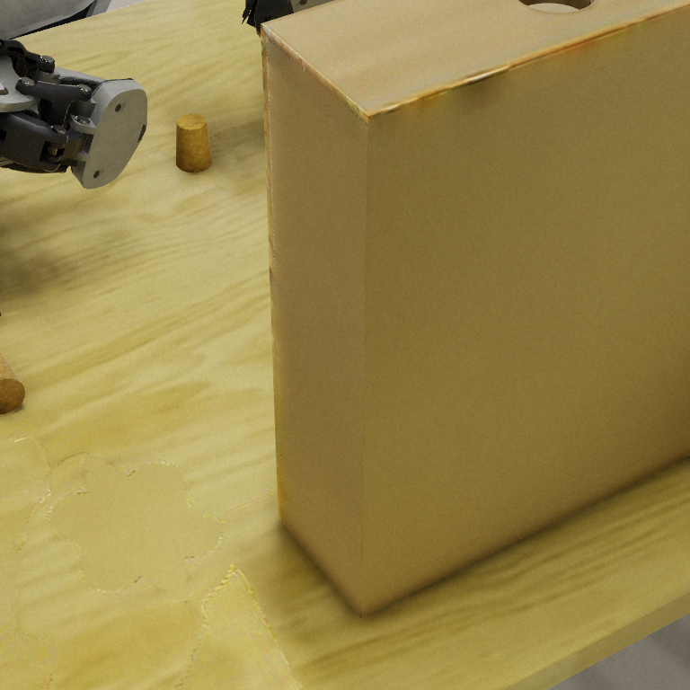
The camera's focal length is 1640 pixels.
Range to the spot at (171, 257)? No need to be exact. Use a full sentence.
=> Seen from the camera, the spot at (171, 257) lies at a depth of 94 centimetres.
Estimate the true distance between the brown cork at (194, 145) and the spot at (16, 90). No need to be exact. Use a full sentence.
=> Between the brown cork at (194, 145) and the spot at (16, 90), the distance is 17 centimetres.
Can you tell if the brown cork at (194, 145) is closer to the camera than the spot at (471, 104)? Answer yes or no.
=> No
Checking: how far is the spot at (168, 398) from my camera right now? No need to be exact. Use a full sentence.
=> Relative to the camera, the spot at (168, 398) sits at a depth of 85 centimetres.
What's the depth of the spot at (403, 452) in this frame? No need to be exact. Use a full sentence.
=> The camera sees the spot at (403, 452) at a depth of 68 centimetres.
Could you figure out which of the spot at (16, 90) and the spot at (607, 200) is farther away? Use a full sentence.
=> For the spot at (16, 90) versus the spot at (607, 200), the deeper object is the spot at (16, 90).
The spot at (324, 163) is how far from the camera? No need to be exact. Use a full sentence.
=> Looking through the camera, the spot at (324, 163) is about 60 centimetres away.
